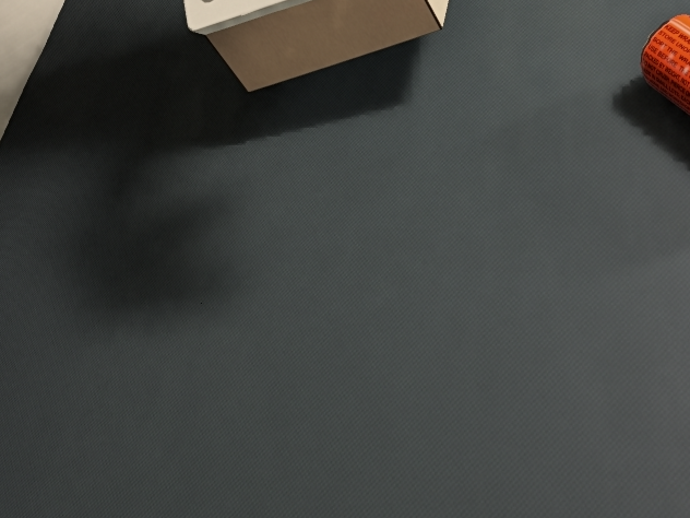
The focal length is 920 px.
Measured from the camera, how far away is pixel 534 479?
201mm

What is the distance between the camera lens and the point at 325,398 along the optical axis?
0.767ft

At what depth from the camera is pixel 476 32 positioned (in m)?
0.275

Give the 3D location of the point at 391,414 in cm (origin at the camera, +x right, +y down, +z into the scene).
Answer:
(1.1, 3.7, 22.3)

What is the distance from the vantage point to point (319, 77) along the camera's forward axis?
0.973ft

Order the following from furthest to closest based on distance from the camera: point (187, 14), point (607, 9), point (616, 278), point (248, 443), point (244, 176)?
point (244, 176), point (607, 9), point (248, 443), point (616, 278), point (187, 14)

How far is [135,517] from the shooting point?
24.1 centimetres

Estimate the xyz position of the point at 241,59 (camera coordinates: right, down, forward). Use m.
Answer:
(-0.030, -0.058, 0.266)

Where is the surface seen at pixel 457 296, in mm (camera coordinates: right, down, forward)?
(28, 9, 232)

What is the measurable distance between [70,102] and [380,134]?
0.480ft

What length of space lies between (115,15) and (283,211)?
0.500 feet

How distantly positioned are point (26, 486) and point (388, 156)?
0.140 m

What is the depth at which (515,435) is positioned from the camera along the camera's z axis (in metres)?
0.207

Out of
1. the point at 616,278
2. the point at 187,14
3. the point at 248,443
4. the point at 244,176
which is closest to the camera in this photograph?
the point at 187,14

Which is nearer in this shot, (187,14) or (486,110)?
(187,14)

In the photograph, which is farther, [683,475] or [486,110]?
[486,110]

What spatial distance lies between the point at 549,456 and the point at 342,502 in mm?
49

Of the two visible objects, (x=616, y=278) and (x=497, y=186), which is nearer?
(x=616, y=278)

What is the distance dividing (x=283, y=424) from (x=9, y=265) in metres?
0.137

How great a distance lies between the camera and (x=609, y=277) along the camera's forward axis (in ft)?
0.710

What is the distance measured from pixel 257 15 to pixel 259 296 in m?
0.098

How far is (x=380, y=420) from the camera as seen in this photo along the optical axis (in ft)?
0.734

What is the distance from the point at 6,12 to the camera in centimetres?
42.2
